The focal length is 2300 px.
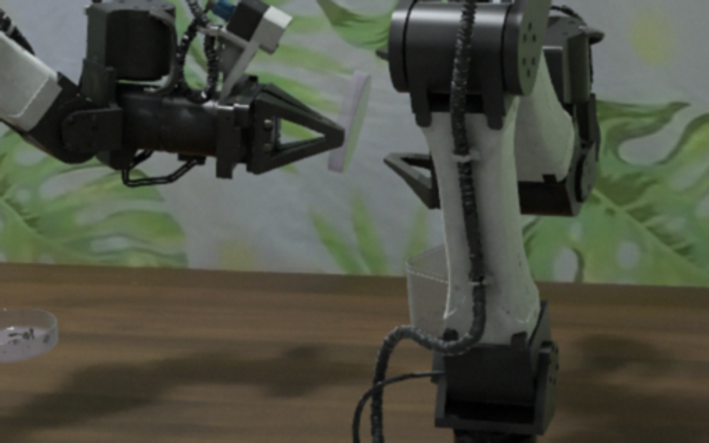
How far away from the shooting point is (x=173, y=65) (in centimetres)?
194.4

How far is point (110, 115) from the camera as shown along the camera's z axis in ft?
6.32

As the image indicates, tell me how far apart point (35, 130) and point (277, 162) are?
0.21m

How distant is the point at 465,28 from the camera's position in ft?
4.92

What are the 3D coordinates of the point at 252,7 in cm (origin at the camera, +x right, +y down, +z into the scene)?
(-8.5, -17.9, 192.0)

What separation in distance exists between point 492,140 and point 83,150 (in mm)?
476

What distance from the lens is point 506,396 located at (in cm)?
168.4

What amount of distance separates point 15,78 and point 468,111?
1.572 feet

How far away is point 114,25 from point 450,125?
459mm

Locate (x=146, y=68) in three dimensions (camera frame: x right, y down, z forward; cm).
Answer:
(-17.6, -13.0, 194.7)

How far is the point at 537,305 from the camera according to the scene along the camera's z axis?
168.4 cm

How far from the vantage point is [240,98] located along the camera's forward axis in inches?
76.05

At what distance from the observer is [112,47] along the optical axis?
1.94 metres

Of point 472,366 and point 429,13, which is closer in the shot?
point 429,13

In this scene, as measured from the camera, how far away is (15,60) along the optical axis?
1880 millimetres

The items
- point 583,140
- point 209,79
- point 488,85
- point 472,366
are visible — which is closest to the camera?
point 488,85

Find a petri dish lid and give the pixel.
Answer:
(353,111)
